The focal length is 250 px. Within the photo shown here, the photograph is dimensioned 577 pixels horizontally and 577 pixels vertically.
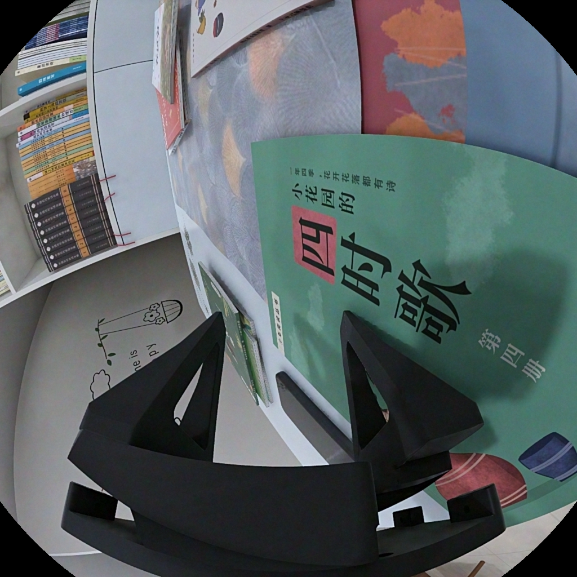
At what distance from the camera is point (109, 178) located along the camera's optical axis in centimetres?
47.0

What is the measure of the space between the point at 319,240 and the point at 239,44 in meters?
0.15

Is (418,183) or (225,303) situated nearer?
(418,183)

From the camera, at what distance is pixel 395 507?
149 mm

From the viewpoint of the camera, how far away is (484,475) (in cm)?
6.1

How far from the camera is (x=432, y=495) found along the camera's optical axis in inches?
3.67

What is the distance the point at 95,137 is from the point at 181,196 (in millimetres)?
320

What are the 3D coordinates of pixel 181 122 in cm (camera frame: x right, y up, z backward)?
(-13.5, 21.0, -24.4)

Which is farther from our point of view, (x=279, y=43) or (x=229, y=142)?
(x=229, y=142)

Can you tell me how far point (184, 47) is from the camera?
19.8 cm

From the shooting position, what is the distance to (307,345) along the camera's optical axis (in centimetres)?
16.3

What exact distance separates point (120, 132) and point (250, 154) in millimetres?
574

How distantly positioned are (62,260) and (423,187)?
2.656 ft

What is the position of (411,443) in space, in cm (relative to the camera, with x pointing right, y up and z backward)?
(3.0, -3.8, -4.6)

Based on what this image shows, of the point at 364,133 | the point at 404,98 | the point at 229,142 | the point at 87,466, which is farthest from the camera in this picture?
the point at 229,142

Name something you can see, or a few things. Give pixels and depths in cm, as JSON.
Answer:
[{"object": "red book", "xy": [175, 112], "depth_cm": 25.9}, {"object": "dark green book", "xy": [216, 304], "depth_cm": 39.4}, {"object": "black phone", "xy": [334, 452], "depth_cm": 19.3}]

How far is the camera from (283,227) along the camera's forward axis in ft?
0.45

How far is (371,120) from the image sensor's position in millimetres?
75
